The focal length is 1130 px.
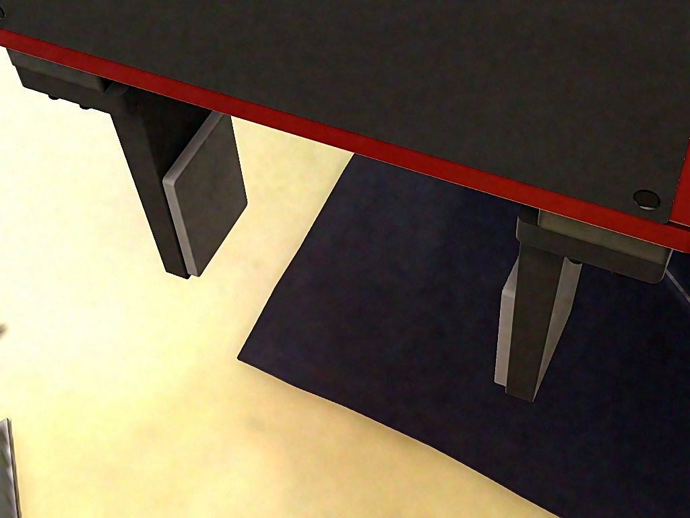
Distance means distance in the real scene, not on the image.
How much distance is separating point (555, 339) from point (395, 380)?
0.322 feet

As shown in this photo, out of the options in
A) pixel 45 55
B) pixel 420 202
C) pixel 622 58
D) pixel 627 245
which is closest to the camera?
pixel 622 58

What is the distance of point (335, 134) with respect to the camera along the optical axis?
204mm

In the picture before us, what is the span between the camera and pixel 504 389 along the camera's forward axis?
0.344m

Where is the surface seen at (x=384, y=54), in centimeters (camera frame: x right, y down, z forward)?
(0.6, -3.3, 18.3)

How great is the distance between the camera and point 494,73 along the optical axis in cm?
17.6

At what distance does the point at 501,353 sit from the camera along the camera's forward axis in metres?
0.250

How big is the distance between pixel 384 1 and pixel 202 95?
0.051 m

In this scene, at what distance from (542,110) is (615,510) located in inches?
7.00

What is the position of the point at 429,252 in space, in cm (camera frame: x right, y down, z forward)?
(2.8, -0.2, 37.1)

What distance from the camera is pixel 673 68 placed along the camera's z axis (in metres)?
0.160

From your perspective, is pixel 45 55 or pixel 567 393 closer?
pixel 45 55

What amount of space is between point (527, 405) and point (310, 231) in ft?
0.310

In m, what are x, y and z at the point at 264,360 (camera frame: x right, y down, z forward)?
(-0.026, 0.032, 0.360)

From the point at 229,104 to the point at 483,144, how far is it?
2.00 inches

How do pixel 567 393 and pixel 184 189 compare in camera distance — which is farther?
pixel 567 393

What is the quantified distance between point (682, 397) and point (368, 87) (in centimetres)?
18.6

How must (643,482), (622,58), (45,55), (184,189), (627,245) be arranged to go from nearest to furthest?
(622,58), (627,245), (45,55), (184,189), (643,482)

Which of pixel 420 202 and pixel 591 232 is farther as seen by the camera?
pixel 420 202

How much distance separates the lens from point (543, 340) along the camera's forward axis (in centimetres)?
23.8

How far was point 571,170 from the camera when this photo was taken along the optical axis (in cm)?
18.5

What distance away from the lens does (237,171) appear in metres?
0.287

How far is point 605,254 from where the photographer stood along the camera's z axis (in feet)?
0.661
